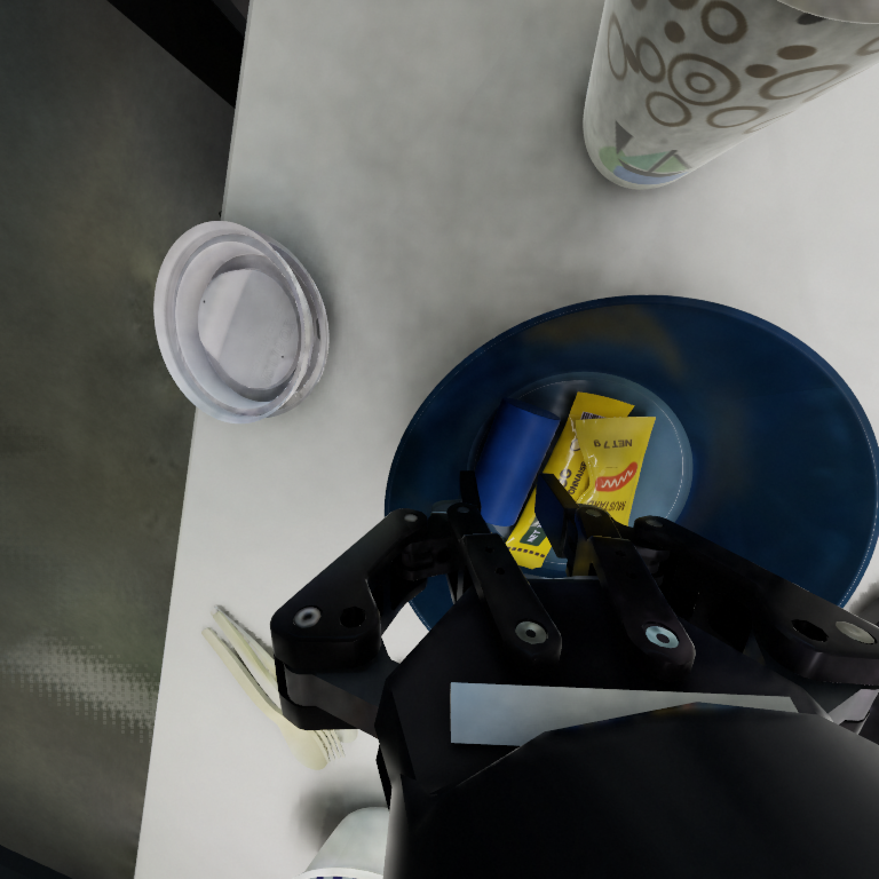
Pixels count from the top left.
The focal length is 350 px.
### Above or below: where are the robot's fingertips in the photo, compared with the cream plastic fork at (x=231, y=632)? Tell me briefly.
In the photo, the robot's fingertips are above the cream plastic fork at (x=231, y=632).

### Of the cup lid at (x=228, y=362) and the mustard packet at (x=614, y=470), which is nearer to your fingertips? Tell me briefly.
Looks like the mustard packet.

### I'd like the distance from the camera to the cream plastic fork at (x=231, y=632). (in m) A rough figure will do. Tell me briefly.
Looks like 0.26 m.

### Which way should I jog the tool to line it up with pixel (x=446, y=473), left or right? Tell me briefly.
Hmm, left.

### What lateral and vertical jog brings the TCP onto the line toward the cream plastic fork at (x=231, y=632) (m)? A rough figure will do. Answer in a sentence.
That's 0.19 m left and 0.14 m down.

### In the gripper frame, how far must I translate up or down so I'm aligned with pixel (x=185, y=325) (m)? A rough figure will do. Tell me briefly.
Around 0.08 m up, I think.

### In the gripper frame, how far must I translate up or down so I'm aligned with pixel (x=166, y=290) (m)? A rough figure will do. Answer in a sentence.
Pixel (x=166, y=290) is 0.09 m up.

